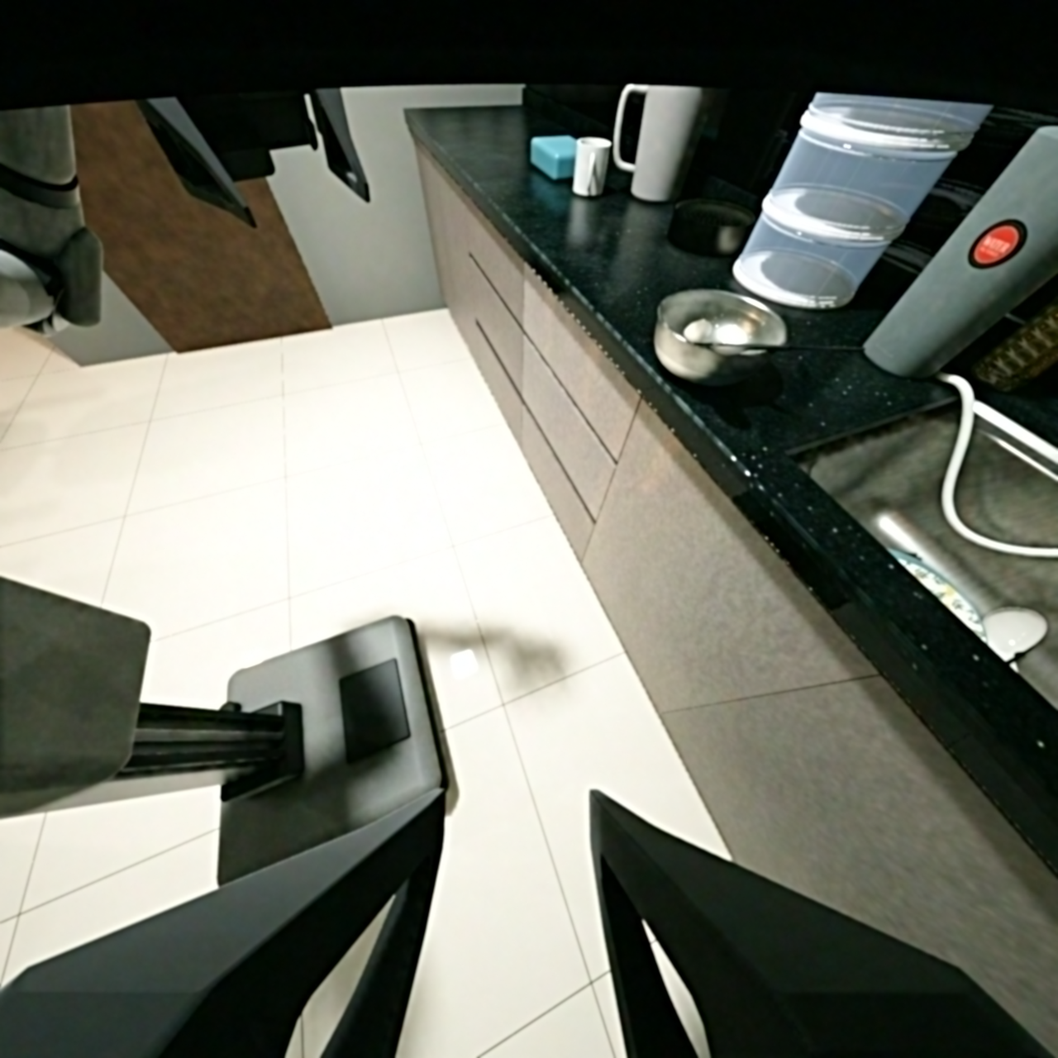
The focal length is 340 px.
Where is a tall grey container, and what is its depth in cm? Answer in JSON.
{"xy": [947, 296], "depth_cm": 47.1}
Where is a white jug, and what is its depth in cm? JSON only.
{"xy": [684, 109], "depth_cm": 80.7}
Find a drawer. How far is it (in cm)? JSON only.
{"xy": [583, 453], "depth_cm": 92.3}
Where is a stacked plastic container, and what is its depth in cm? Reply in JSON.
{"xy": [779, 253], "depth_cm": 63.5}
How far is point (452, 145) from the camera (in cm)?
123.5
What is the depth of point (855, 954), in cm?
3.1
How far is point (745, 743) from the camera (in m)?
0.639
